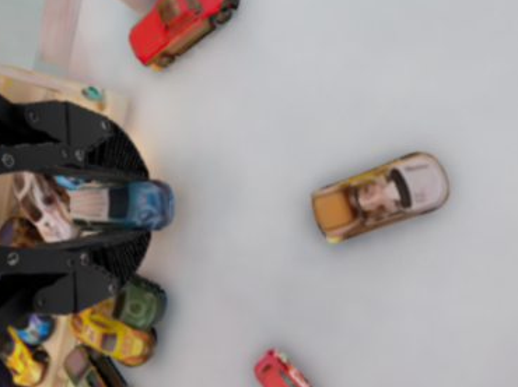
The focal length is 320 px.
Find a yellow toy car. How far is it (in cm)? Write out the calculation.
Position in the image: (16, 351)
Edges: (10, 370), (34, 345)
Apparent span = sqrt((34 - 10)**2 + (370 - 345)**2) = 35 px
Physical span ~ 2.6 cm
Depth = focal length * physical span / apparent span = 320 * 2.6 / 35 = 23.8 cm
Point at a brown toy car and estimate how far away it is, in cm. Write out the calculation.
Position in the image: (350, 201)
Edges: (371, 169), (390, 224)
Apparent span = sqrt((390 - 371)**2 + (224 - 169)**2) = 58 px
Physical span ~ 2.8 cm
Depth = focal length * physical span / apparent span = 320 * 2.8 / 58 = 15.4 cm
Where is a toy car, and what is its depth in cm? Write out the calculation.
Position in the image: (98, 210)
Edges: (70, 205), (173, 205)
Apparent span = 173 - 70 = 103 px
Physical span ~ 6.1 cm
Depth = focal length * physical span / apparent span = 320 * 6.1 / 103 = 19.0 cm
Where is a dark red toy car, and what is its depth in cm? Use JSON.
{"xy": [102, 386], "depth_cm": 22.1}
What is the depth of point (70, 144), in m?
0.121
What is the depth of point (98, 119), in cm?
14.0
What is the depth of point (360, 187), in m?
0.147
